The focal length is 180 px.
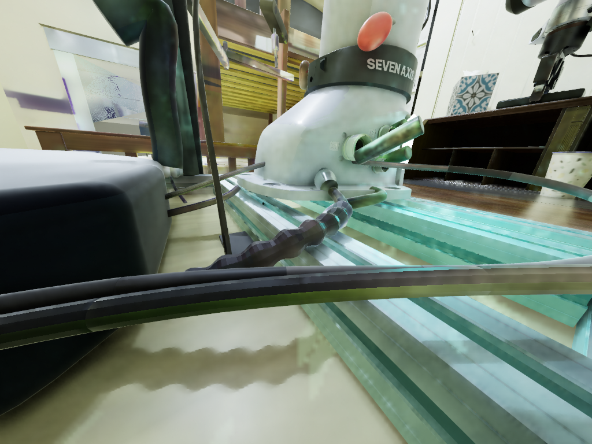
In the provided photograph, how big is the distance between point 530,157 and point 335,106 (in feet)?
3.479

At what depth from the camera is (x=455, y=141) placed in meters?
0.913

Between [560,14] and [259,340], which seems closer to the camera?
[259,340]

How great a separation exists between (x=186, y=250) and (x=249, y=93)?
215.8 cm

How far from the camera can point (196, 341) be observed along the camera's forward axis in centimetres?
8.3

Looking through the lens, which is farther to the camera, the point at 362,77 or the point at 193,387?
the point at 362,77

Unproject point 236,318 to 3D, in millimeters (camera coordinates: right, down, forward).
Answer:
(-31, 51, 96)

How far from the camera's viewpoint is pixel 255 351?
0.263 ft

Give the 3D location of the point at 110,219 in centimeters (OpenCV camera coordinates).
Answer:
(-7.4, -0.1, 7.2)

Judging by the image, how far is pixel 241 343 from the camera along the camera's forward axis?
0.272 ft

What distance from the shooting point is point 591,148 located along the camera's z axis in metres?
0.609

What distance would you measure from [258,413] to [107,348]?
71mm

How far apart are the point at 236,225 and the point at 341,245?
0.510 ft

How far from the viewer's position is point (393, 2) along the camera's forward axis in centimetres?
16.3

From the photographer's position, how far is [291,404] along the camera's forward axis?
0.063 metres

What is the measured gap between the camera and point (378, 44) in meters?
0.152

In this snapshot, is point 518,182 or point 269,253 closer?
point 269,253
